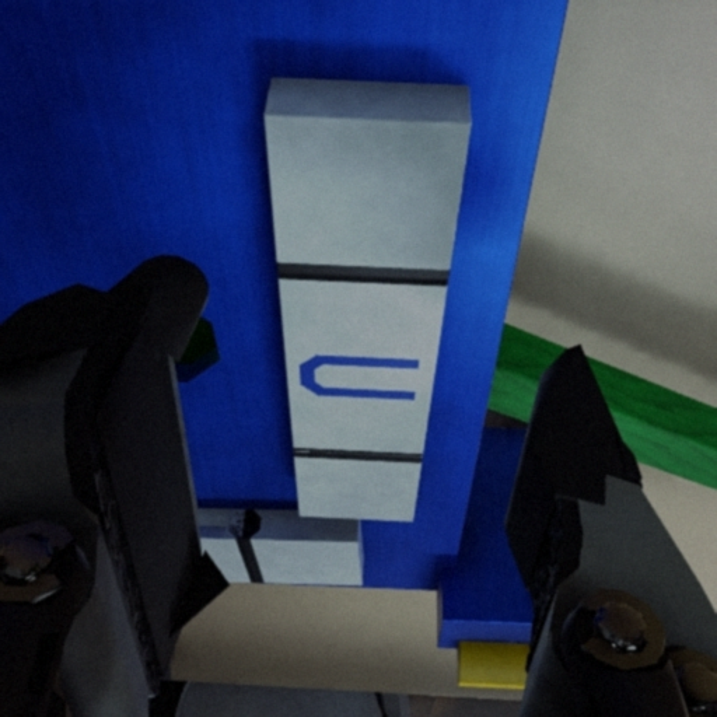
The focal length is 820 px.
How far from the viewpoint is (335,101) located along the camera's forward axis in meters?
0.11

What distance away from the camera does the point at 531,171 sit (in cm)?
12.7

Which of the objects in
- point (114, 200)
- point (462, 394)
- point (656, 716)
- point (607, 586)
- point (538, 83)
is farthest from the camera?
point (462, 394)

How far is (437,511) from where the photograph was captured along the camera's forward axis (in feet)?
0.71

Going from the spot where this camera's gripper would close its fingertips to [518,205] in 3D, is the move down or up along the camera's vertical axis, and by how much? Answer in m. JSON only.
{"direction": "up", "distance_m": 0.027}

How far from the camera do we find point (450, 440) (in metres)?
0.19

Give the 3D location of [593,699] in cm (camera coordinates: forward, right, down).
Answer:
(7.8, 2.2, 3.2)

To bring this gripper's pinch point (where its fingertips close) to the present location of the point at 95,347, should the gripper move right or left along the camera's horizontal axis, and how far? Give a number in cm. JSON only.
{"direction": "left", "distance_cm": 3.1}

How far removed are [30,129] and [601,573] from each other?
103 mm

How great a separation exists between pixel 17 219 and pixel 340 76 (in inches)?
2.47

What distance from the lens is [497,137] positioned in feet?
0.40

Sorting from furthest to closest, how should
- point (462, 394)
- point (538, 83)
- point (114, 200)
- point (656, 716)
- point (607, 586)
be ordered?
point (462, 394) > point (114, 200) > point (538, 83) > point (607, 586) > point (656, 716)

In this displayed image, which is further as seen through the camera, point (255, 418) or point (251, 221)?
point (255, 418)

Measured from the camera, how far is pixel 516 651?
24.3 centimetres

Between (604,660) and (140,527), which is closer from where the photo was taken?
(604,660)

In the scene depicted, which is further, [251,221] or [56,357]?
[251,221]

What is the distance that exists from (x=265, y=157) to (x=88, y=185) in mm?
30

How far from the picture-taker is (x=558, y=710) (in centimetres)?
8.8

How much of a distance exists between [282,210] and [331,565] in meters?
0.13

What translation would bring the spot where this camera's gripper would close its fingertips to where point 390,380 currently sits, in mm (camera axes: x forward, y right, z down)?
(23, 4, 2)

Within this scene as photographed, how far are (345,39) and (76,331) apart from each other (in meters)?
0.05

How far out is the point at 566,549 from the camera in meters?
0.10

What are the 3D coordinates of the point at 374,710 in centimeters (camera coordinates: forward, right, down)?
(58.3, 1.1, 25.0)

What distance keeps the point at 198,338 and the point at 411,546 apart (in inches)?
3.28

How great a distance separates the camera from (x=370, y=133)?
0.11m

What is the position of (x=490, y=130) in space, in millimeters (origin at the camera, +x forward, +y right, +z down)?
(122, 20, -34)

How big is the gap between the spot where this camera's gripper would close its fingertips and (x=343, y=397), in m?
0.03
